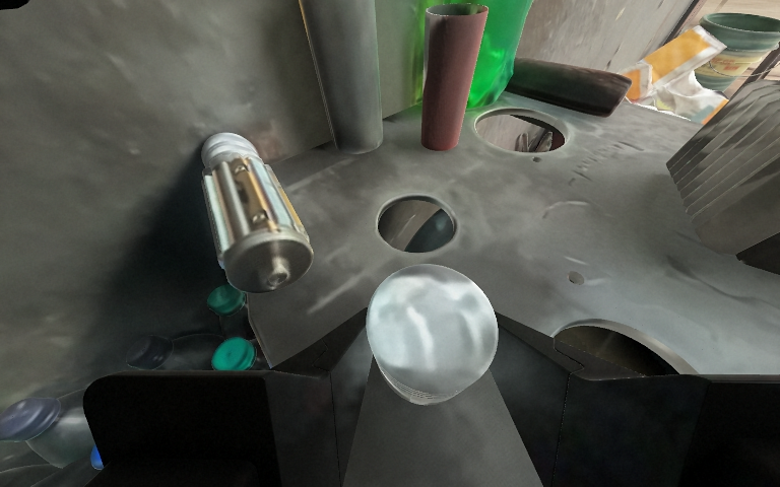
Seen from the camera, the grey tube at [355, 88] lies at a depth of twenty centimetres.
Ignoring sideways offset, the brown rod is ahead of the fingertips along the approach axis by twenty-one centimetres.
With the gripper as reference, the dusty red tube at [448, 90] sits to the right.
To be in line with the brown rod, the fingertips should slide eighteen centimetres right.
